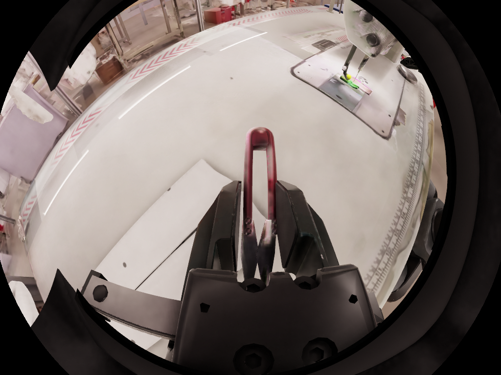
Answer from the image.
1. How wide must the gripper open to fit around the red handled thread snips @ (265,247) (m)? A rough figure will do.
0.02
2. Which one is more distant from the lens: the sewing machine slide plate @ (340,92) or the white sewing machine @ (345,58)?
white sewing machine
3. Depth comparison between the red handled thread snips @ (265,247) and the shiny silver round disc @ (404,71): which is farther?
shiny silver round disc
